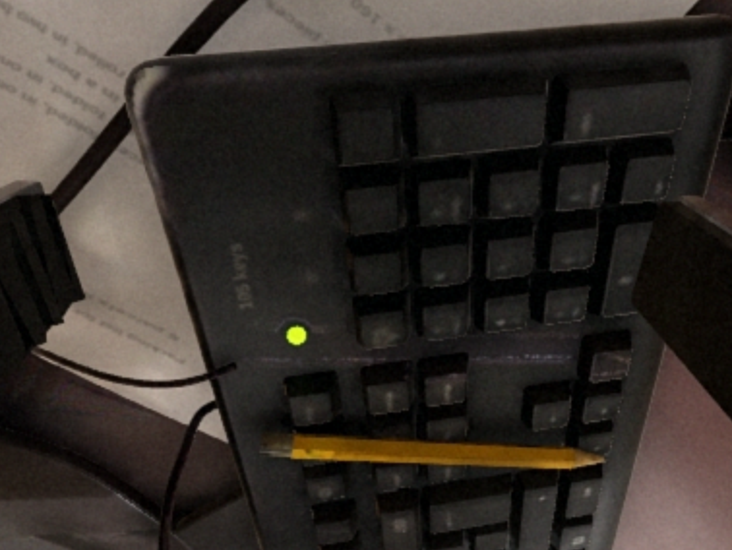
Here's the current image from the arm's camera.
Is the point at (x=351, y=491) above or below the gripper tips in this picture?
Below

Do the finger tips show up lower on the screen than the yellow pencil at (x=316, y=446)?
No

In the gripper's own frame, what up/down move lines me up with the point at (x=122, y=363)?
Down 9.1 cm

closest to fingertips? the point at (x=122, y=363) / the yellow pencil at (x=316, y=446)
The yellow pencil at (x=316, y=446)

